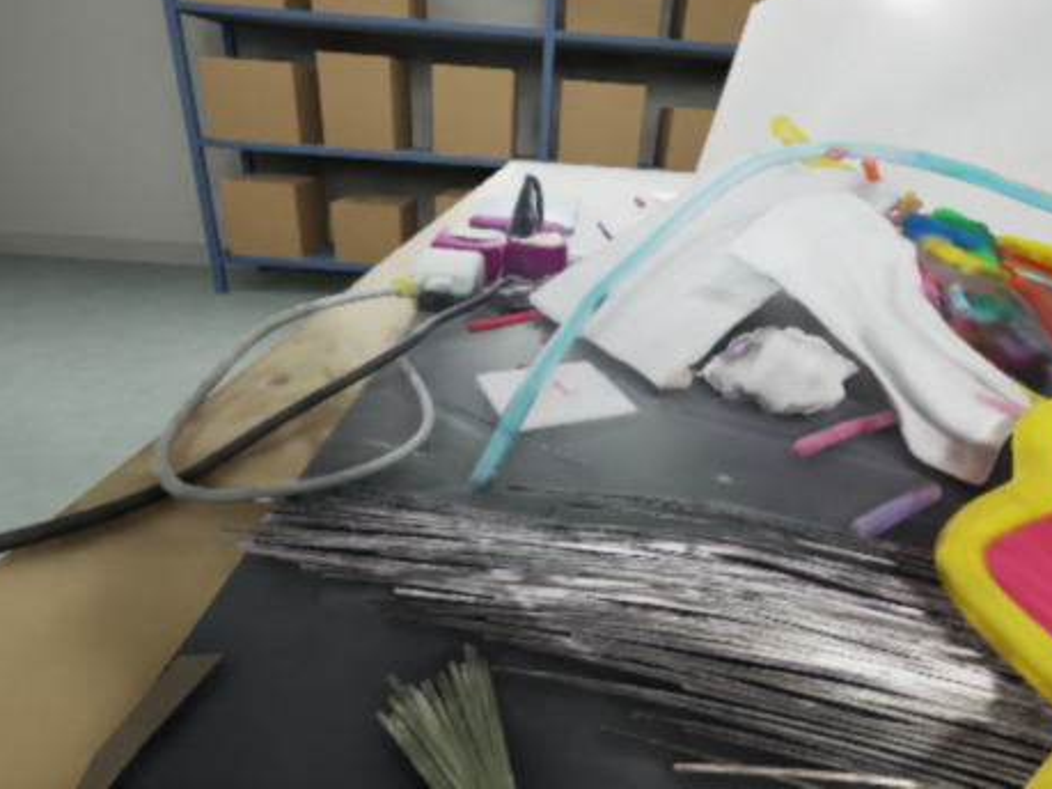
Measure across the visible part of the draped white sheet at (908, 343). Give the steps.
Real size ≈ 14.2 cm
Opposite edges: (777, 204), (1003, 444)
Size in the image = √((1003 − 777)² + (444 − 204)²) = 330 px
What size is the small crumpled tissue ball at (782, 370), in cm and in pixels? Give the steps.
Real size ≈ 5.9 cm
Opposite edges: (721, 352), (842, 388)
Size in the image = √((842 − 721)² + (388 − 352)²) = 126 px
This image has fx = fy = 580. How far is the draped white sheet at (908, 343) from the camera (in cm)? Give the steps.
Depth = focal length × real size / size in the image = 580 × 14.2 / 330 = 25.0 cm
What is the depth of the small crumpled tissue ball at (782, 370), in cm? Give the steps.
Depth = focal length × real size / size in the image = 580 × 5.9 / 126 = 27.2 cm
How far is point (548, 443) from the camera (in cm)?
22.6
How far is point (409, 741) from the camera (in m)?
0.111
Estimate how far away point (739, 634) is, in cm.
13.8
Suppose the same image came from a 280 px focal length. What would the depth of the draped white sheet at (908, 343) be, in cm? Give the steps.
Depth = focal length × real size / size in the image = 280 × 14.2 / 330 = 12.0 cm
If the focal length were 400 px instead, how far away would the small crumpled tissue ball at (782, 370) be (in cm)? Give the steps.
Depth = focal length × real size / size in the image = 400 × 5.9 / 126 = 18.7 cm
